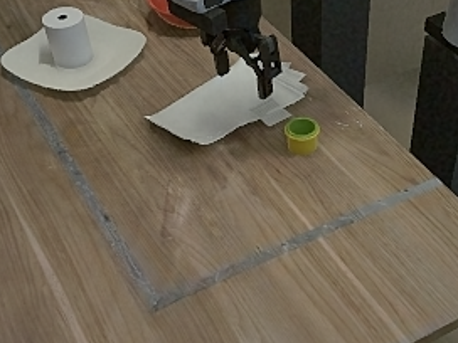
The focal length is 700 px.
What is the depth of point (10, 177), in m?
1.072
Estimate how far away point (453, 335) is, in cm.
192.6
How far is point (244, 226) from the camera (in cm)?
100.3
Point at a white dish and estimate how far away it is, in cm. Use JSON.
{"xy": [115, 56], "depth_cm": 128.1}
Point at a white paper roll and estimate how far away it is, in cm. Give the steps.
Pixel: (56, 22)
Endpoints: (60, 8), (76, 67)
Size in the image = sqrt((76 - 60)**2 + (67 - 8)**2) = 61 px
Real size ~ 10.2 cm
Depth = focal length * real size / size in the image = 700 * 10.2 / 61 = 117.0 cm
